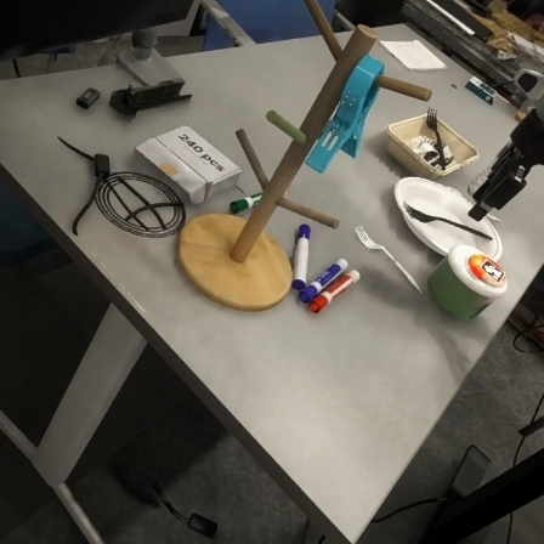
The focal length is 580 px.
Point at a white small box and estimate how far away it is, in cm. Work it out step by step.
Position in the image: (191, 151)
Opposite edges: (158, 136), (223, 191)
Size in the image = sqrt((223 - 158)**2 + (191 - 136)**2) = 85 px
True size ~ 12.6 cm
Depth = focal length * true size / size in the image = 580 * 12.6 / 85 = 86.0 cm
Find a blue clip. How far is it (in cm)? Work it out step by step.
Position in the image: (366, 67)
Opposite edges: (324, 171), (381, 62)
Size in the image = sqrt((381 - 324)**2 + (171 - 62)**2) = 123 px
True size ~ 11.8 cm
Depth = focal length * true size / size in the image = 580 * 11.8 / 123 = 55.6 cm
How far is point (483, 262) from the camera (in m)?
0.907
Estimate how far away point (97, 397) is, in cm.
88.7
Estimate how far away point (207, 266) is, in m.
0.744
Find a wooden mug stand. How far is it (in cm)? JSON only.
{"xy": [226, 256], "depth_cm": 77.2}
